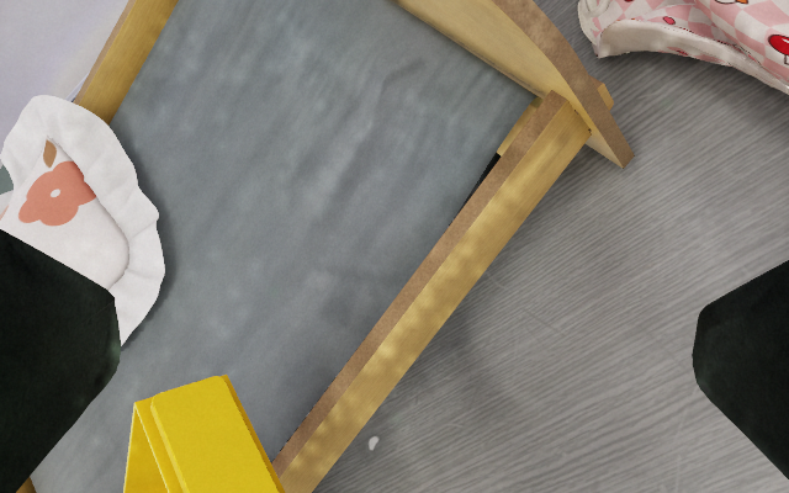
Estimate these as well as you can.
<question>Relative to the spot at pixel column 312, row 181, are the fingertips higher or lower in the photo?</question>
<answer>lower</answer>
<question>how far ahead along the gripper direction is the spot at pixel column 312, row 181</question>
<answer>28.4 cm</answer>
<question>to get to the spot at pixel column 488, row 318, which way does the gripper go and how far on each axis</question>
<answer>right by 5.8 cm; down by 14.7 cm; forward by 25.2 cm</answer>
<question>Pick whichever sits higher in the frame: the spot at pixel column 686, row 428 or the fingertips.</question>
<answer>the fingertips</answer>
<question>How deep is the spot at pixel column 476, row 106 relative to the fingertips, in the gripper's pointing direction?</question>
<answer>23.9 cm</answer>
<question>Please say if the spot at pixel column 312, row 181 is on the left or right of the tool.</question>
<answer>left</answer>
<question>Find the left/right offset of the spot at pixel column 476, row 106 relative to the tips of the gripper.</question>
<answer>right by 4.1 cm</answer>
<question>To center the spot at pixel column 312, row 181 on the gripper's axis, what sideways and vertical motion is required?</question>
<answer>left by 5.7 cm; down by 6.4 cm</answer>
